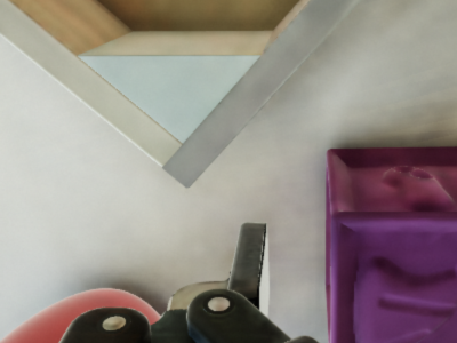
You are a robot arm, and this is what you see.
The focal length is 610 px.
Measured at the fingertips, my distance to pixel 409,48 is 65 mm.
Your fingertips get to pixel 413,142 if you move the hand 8 mm to the right, 16 mm up and 44 mm forward.
Taken left-right from the claw, pixel 169,217 is located 76 mm to the left.
Pixel 169,217 lies ahead of the gripper tips, along the gripper axis, by 44 mm.
